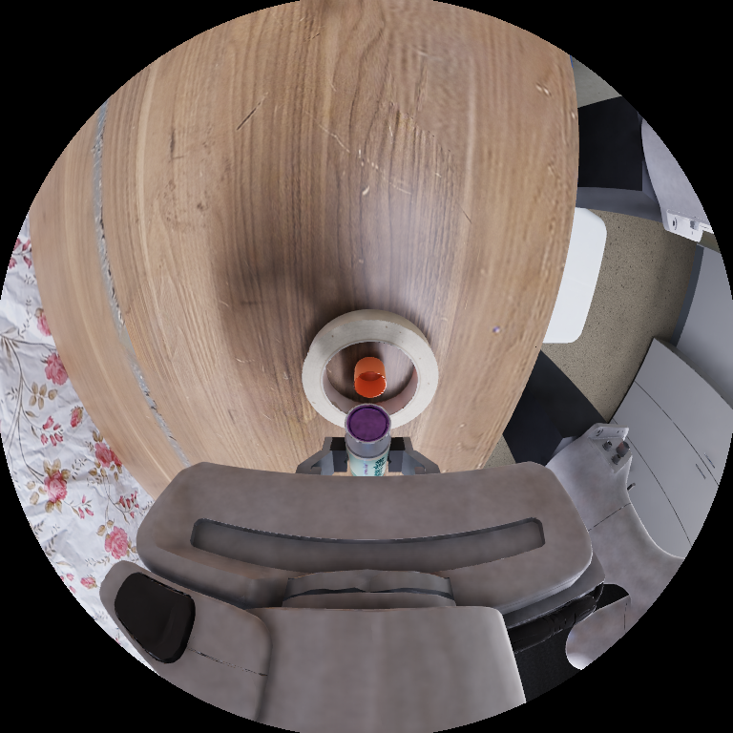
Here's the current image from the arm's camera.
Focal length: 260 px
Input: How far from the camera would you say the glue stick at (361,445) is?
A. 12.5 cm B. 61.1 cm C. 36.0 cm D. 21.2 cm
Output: A
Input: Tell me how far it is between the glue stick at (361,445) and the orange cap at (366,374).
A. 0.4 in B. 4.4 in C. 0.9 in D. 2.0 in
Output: B
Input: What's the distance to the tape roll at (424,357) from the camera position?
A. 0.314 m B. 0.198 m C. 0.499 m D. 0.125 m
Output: B
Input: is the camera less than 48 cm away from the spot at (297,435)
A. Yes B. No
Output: A
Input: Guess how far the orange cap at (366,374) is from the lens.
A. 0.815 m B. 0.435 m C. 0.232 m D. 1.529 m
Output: C
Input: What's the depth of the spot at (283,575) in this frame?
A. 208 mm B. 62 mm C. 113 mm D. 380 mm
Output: B
